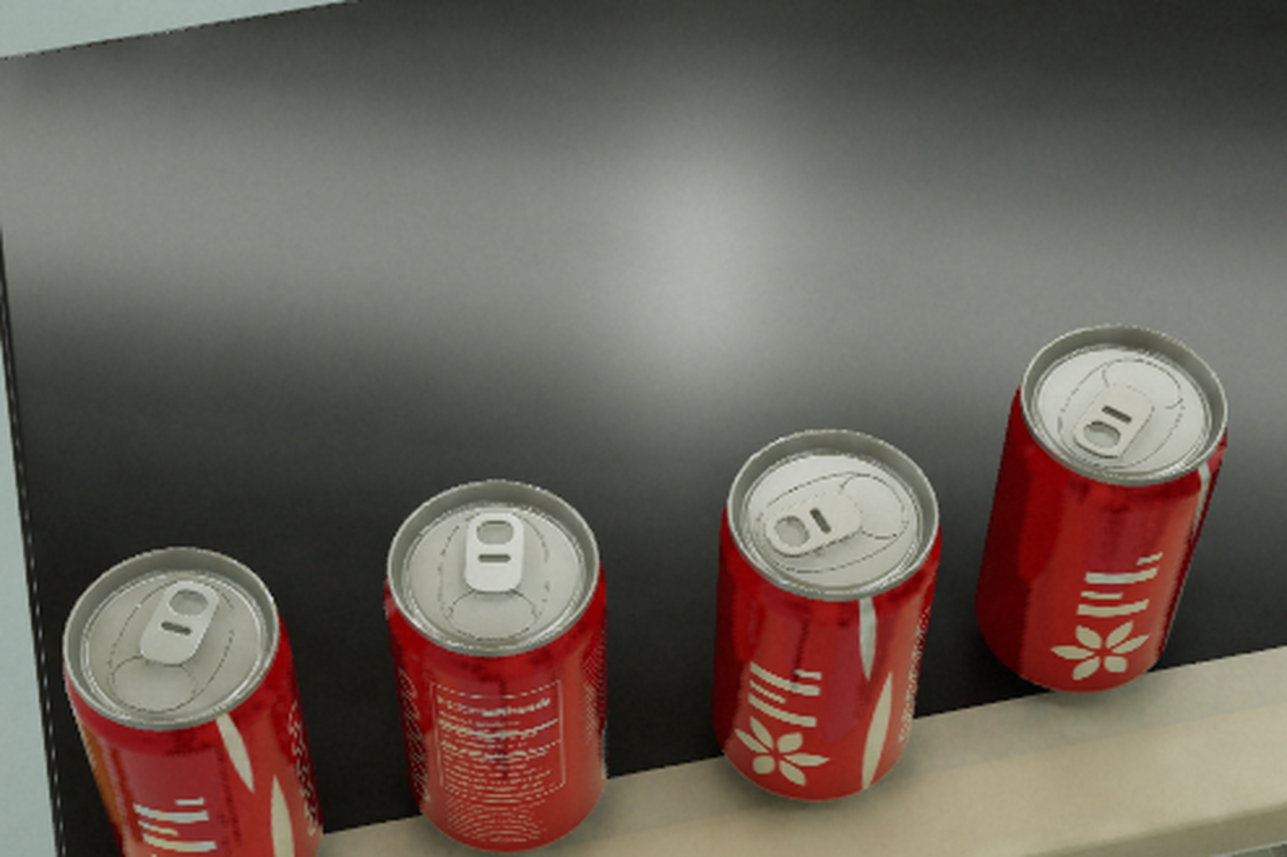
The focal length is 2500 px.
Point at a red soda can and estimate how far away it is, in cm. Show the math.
Location: (1069, 618)
Endpoints: (1052, 690), (1142, 328)
Size in pixels = sqrt((1142 - 1052)^2 + (690 - 328)^2) = 373 px
True size ≈ 10.7 cm
Depth = focal length * true size / size in pixels = 2500 * 10.7 / 373 = 71.7 cm
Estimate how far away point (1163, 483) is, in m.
0.632
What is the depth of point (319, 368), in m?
0.794
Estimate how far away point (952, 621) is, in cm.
72.8
